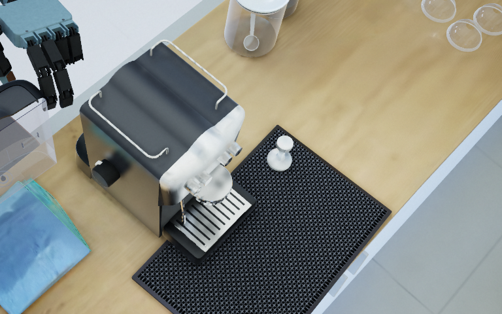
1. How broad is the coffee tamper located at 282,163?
0.04 metres
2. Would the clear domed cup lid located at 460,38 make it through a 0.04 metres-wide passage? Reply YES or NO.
NO
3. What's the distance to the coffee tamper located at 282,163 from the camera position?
1.60 metres
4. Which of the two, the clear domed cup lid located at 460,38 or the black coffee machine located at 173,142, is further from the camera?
the clear domed cup lid
